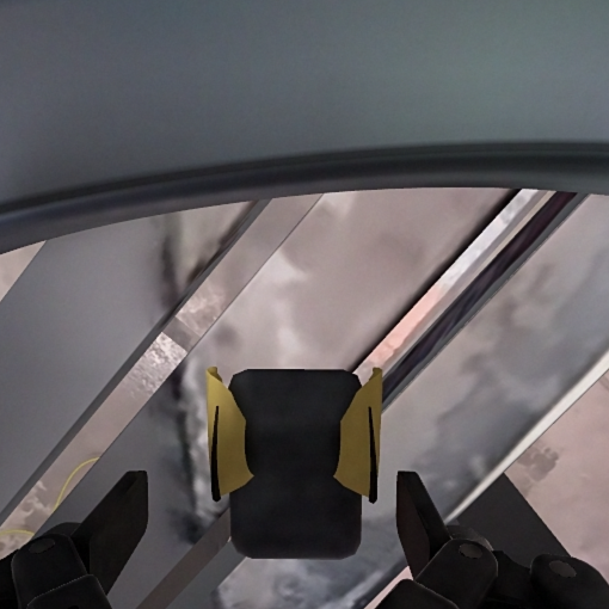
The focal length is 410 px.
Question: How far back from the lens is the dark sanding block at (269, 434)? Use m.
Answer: 0.146

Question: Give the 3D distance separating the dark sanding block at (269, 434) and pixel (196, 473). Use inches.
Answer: 1.7

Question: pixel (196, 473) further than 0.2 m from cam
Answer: no

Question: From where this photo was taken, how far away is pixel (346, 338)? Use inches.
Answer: 6.2

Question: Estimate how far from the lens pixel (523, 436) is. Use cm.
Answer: 16.2

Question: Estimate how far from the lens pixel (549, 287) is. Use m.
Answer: 0.151

